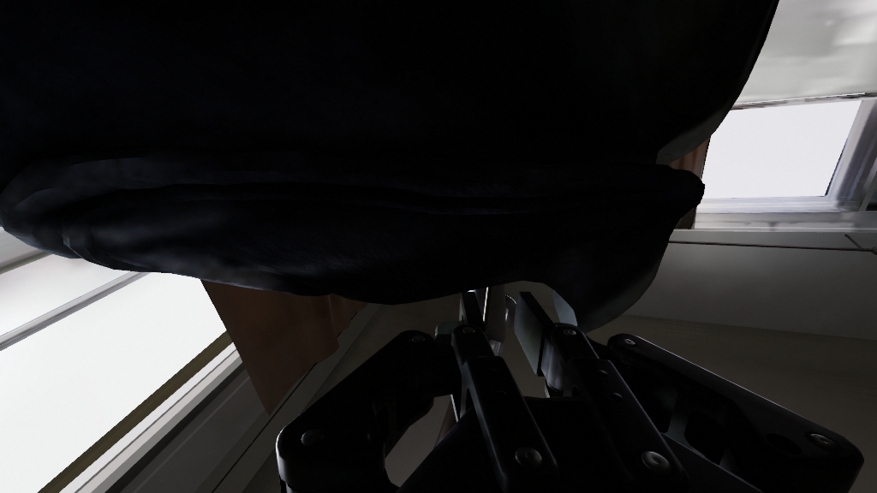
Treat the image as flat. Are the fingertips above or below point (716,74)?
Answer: Below
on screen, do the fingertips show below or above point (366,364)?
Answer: Above
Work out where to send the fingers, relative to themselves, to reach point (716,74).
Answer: 12.7 centimeters to the right, 11.6 centimeters up, 5.1 centimeters forward
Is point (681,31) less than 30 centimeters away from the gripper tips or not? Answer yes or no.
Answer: Yes
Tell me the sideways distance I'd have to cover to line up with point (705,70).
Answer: 10.8 centimeters to the right
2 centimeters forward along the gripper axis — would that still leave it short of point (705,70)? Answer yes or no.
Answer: Yes
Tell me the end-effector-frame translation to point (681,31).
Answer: 7.4 centimeters to the right, 12.4 centimeters up, 0.6 centimeters forward
